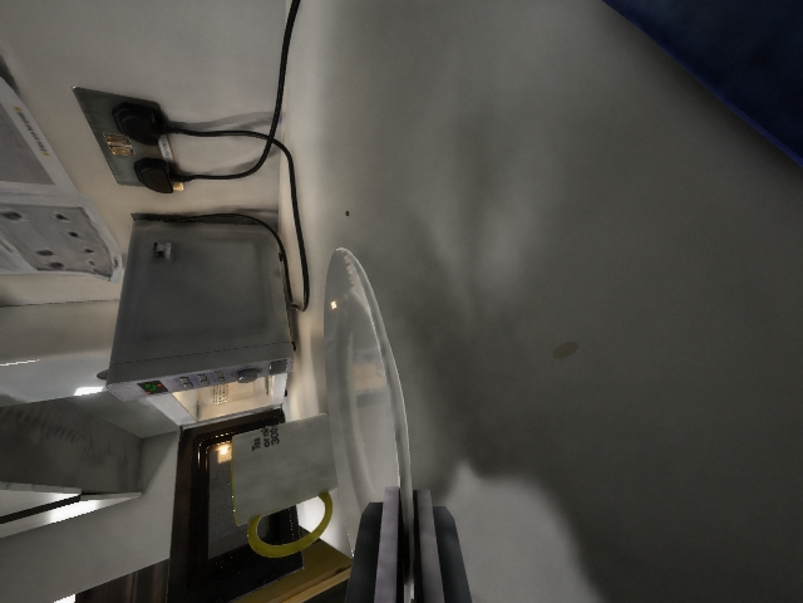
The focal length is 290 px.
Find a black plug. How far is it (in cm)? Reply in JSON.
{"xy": [142, 127], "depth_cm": 39.7}
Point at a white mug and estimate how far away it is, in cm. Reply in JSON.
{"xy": [266, 479], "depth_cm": 26.9}
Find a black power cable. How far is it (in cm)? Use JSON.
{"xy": [306, 303], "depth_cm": 38.4}
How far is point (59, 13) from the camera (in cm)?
31.0
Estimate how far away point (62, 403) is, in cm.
96.2
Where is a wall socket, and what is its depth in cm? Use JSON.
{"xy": [103, 101], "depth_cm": 37.9}
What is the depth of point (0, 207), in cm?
44.6
